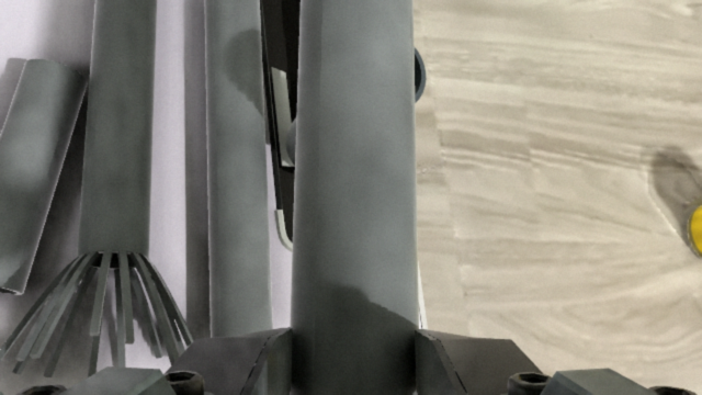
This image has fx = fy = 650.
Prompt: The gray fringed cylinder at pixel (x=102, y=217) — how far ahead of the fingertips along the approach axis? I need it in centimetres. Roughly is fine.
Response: Approximately 7 cm.

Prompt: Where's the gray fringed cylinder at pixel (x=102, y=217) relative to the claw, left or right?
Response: Left, as far as I can tell.

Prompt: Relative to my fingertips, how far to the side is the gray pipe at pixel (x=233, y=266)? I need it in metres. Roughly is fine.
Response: Maybe 0.04 m to the left.

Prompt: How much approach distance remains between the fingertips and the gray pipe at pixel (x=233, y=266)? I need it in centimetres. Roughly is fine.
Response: It's 9 cm.

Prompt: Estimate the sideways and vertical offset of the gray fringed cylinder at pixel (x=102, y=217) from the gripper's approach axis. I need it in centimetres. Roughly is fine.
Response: Shift 8 cm to the left and 2 cm up.

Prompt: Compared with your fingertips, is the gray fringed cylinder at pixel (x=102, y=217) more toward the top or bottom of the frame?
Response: The gray fringed cylinder at pixel (x=102, y=217) is closer to the top edge than the fingertips.

